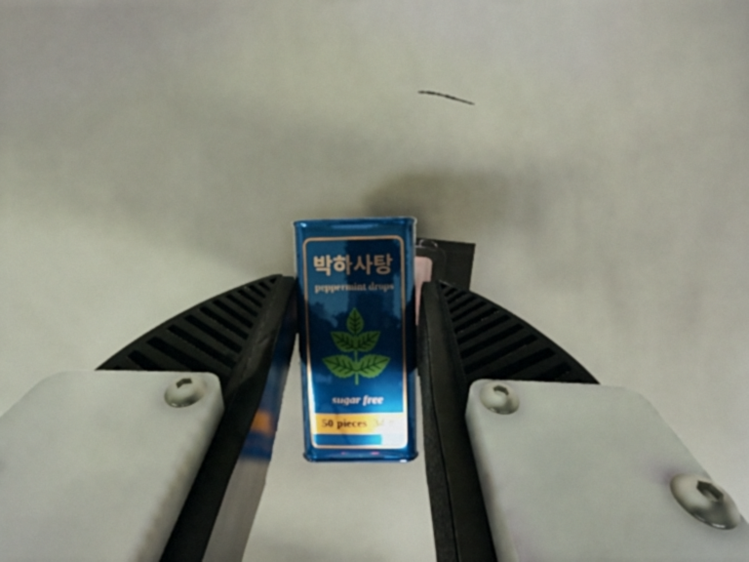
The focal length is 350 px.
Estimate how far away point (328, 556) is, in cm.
16.9
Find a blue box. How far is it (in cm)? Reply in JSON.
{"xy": [334, 306], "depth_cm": 10.9}
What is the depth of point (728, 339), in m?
0.15
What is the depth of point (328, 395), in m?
0.11
